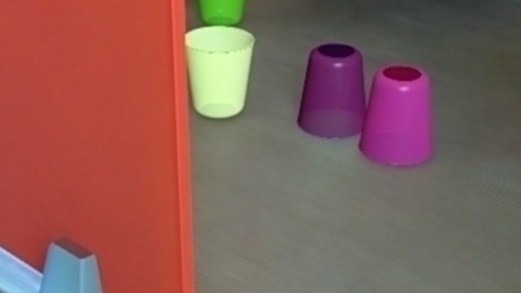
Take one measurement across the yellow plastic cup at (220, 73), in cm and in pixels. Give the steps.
True size ≈ 10.5 cm
Opposite edges: (220, 26), (220, 117)
Size in the image = 117 - 26 = 91 px
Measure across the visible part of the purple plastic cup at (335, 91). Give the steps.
True size ≈ 10.1 cm
Opposite edges: (327, 138), (344, 44)
Size in the image = √((344 - 327)² + (138 - 44)²) = 96 px
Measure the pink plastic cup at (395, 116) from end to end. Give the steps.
True size ≈ 10.0 cm
Opposite edges: (395, 65), (395, 164)
Size in the image = 164 - 65 = 99 px
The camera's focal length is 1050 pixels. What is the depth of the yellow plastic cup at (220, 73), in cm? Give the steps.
Depth = focal length · true size / size in the image = 1050 · 10.5 / 91 = 121.2 cm
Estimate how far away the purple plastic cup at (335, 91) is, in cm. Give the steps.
Depth = focal length · true size / size in the image = 1050 · 10.1 / 96 = 110.5 cm
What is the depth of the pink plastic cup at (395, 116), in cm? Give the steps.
Depth = focal length · true size / size in the image = 1050 · 10.0 / 99 = 106.1 cm
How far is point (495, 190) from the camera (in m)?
1.012
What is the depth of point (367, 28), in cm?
140.4
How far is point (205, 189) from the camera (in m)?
1.009
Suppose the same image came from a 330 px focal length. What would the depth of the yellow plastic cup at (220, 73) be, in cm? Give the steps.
Depth = focal length · true size / size in the image = 330 · 10.5 / 91 = 38.1 cm
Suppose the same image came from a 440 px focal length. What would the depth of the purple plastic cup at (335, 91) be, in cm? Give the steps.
Depth = focal length · true size / size in the image = 440 · 10.1 / 96 = 46.3 cm
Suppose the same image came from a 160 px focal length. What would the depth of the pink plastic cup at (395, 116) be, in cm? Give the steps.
Depth = focal length · true size / size in the image = 160 · 10.0 / 99 = 16.2 cm
